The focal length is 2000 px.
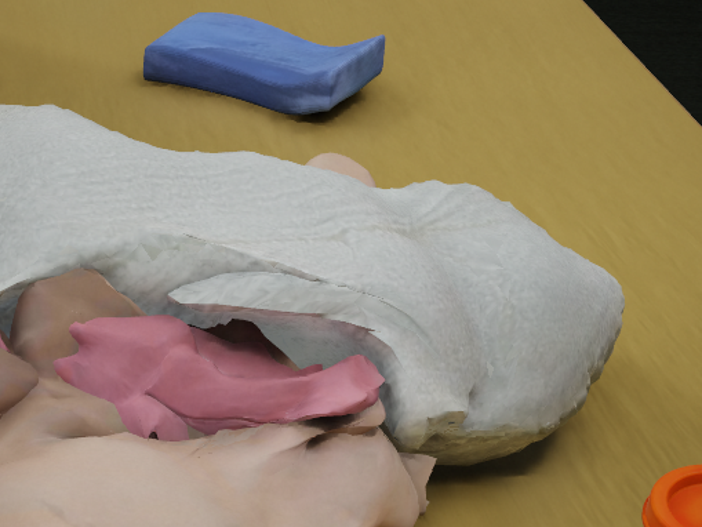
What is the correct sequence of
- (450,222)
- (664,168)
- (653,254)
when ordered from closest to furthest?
(450,222) < (653,254) < (664,168)

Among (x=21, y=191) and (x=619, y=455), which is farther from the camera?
(x=619, y=455)

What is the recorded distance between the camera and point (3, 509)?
58.4 cm

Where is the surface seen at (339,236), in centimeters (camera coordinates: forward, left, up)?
(65.5, 0.4, 0.9)

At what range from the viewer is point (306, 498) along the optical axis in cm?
62.3

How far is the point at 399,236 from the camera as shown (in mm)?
662

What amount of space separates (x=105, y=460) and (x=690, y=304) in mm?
313

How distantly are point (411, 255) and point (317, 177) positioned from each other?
42mm

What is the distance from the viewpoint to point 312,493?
625 millimetres

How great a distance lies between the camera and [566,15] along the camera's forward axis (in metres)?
1.148

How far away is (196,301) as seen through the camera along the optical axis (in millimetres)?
635

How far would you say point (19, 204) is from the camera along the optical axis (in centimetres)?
64.2

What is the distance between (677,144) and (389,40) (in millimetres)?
182

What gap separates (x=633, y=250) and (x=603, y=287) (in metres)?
0.174

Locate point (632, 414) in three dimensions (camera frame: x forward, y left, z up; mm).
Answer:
(738, -104, -56)

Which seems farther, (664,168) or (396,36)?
(396,36)

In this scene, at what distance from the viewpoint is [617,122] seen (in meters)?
1.004

